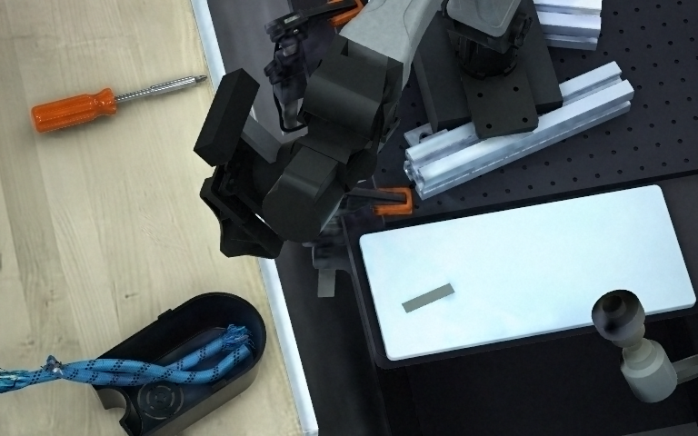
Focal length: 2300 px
<question>how far away is the blue rope at (217,371) from the camera in this shot</question>
<answer>The blue rope at (217,371) has a depth from the camera of 7.4 feet.</answer>
<question>Which has more distance from the camera: the spot at (625,412) or the orange screwdriver at (86,102)?</question>
<answer>Given the orange screwdriver at (86,102) and the spot at (625,412), the farther one from the lens is the spot at (625,412).</answer>
<question>For this image, determine the depth of the spot at (493,338).</question>
<answer>The range from the camera to the spot at (493,338) is 8.0 feet.</answer>
<question>Please tell me the depth of the white rectangular slab at (451,278) as seen from the camera.</question>
<answer>The image puts the white rectangular slab at (451,278) at a depth of 8.1 feet.</answer>
<question>Give me the depth of the spot at (177,393).</question>
<answer>The spot at (177,393) is at a depth of 7.4 feet.</answer>
<question>The spot at (594,50) further away than the spot at (347,185)? (yes/no)</question>
<answer>Yes.</answer>
<question>Let me know the depth of the spot at (90,156).</question>
<answer>The camera depth at the spot at (90,156) is 7.8 feet.</answer>
